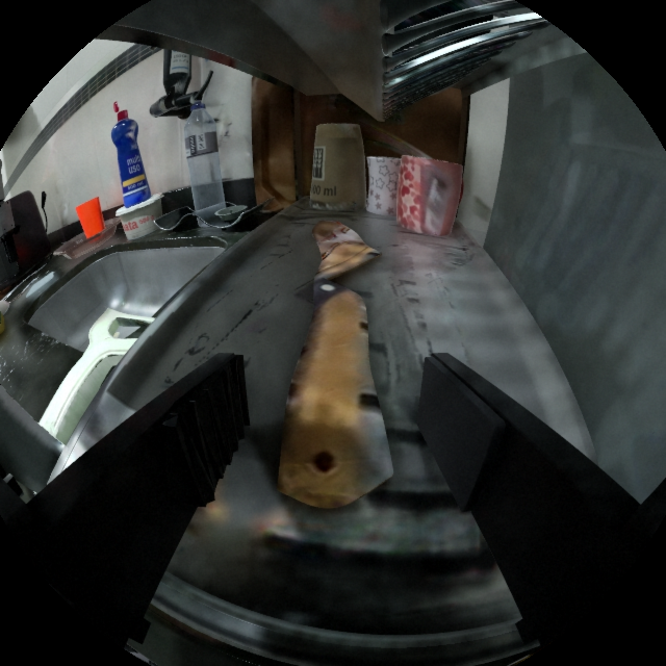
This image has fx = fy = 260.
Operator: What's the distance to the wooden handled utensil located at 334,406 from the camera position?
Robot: The wooden handled utensil located at 334,406 sits about 3.9 in away.
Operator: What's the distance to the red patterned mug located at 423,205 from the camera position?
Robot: The red patterned mug located at 423,205 sits about 10.0 in away.
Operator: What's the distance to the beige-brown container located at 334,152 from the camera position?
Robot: The beige-brown container located at 334,152 sits about 11.6 in away.
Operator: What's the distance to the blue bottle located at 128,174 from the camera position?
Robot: The blue bottle located at 128,174 sits about 13.7 in away.
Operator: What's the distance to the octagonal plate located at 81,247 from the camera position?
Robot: The octagonal plate located at 81,247 sits about 15.7 in away.
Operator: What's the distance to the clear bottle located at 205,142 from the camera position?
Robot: The clear bottle located at 205,142 sits about 12.6 in away.
